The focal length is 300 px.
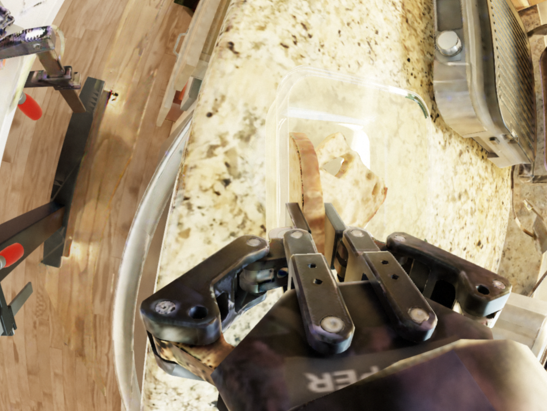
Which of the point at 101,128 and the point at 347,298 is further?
the point at 101,128

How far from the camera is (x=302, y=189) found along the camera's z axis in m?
0.153

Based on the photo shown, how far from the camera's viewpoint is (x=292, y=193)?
0.182m

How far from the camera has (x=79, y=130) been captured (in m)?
0.827

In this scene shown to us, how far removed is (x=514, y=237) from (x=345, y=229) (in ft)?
1.915

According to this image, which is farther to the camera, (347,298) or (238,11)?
(238,11)

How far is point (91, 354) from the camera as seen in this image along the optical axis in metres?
0.974

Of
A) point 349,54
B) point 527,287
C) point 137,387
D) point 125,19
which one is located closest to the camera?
point 349,54

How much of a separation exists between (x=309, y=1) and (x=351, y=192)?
0.637 feet

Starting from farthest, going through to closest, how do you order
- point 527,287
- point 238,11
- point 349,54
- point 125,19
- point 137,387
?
point 125,19, point 527,287, point 137,387, point 349,54, point 238,11

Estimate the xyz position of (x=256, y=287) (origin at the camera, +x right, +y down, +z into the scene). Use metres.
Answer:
(-0.007, 0.033, 0.118)

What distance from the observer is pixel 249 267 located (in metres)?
0.115

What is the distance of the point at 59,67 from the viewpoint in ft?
0.815

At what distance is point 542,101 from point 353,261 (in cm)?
69.2

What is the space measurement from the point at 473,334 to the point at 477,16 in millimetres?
405

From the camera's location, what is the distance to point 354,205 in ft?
0.883

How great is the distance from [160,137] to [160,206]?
82.5 cm

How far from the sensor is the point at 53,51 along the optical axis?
0.699 feet

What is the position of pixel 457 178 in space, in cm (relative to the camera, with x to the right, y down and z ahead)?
(26.8, -3.7, 38.2)

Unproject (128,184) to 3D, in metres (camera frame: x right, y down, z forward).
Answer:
(-0.526, -0.076, 1.007)

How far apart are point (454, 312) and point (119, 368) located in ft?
1.222

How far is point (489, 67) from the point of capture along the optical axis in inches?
10.52
